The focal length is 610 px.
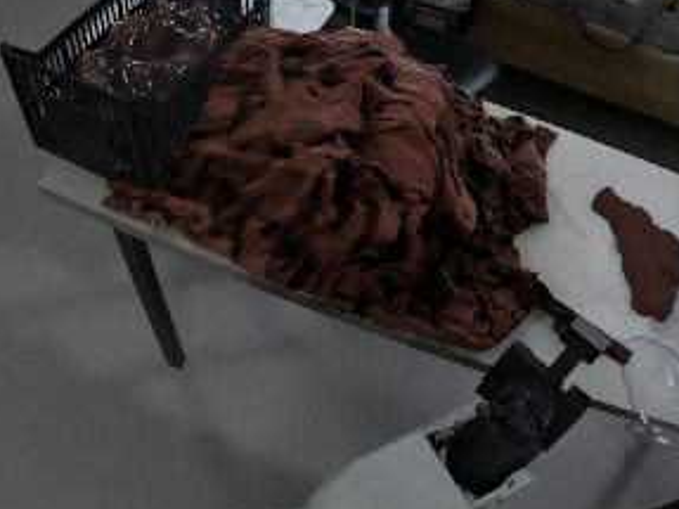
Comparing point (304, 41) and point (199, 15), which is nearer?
point (304, 41)

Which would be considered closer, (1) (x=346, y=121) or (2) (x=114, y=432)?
(1) (x=346, y=121)

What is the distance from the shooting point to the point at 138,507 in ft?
4.95

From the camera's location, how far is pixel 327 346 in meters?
1.82

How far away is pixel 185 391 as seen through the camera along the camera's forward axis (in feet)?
5.59

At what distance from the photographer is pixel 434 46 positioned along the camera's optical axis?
2055mm

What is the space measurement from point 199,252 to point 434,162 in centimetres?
37.6

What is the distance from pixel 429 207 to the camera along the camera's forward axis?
82.6 cm

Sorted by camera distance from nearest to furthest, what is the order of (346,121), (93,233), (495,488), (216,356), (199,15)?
(495,488), (346,121), (199,15), (216,356), (93,233)

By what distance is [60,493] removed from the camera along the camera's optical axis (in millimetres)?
1496

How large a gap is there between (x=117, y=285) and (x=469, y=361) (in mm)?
1348

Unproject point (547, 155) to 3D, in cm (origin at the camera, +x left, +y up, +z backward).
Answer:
(-39.2, 18.3, -108.6)

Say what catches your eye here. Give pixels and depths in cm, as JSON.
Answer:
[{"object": "heaped brown garment", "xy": [405, 74], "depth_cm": 90.5}, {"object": "brown cloth", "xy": [639, 245], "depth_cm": 95.7}, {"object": "black crate", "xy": [91, 138], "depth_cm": 88.9}]

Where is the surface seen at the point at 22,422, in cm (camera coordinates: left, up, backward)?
(93.2, -51.1, -158.8)

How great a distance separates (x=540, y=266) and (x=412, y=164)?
0.985ft

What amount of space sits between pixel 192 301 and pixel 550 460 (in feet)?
3.90

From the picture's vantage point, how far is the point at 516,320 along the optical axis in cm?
86.0

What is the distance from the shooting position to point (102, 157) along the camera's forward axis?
0.92 metres
